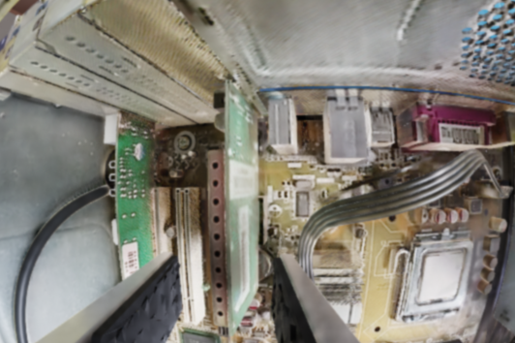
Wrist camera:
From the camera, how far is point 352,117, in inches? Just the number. 3.8
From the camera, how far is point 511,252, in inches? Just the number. 3.7
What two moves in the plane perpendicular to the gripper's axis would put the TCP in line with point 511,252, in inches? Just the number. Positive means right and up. (7.5, -0.5)
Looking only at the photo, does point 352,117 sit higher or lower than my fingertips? higher
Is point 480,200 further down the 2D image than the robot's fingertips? no
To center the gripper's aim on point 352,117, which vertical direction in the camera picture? up
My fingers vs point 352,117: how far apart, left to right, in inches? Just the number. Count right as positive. 2.1
